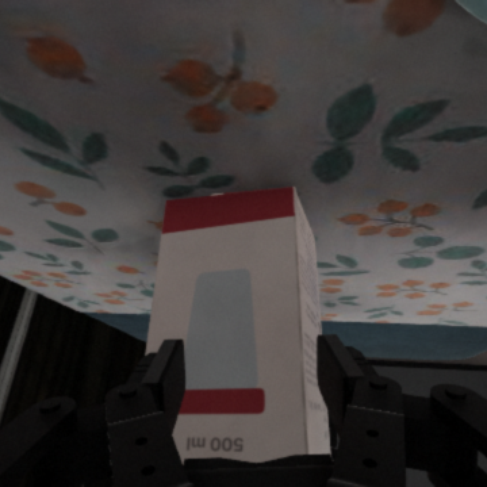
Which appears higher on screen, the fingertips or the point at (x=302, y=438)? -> the fingertips
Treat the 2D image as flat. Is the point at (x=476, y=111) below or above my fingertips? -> above
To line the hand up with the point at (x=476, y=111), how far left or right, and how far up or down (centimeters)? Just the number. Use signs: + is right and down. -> 10.7, -10.2
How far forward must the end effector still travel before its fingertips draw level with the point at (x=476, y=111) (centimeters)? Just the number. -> 4.8
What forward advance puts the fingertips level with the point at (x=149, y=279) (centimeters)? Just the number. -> 30.3
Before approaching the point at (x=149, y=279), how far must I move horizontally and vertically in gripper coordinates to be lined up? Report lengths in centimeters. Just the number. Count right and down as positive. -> -11.1, 3.8
